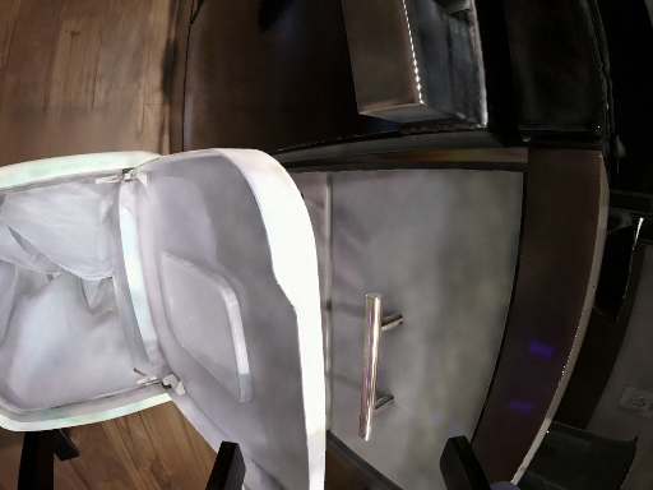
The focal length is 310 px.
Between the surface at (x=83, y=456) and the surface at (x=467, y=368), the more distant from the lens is the surface at (x=83, y=456).
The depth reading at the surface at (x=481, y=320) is 6.5 in.
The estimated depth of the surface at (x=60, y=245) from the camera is 13.2 in.
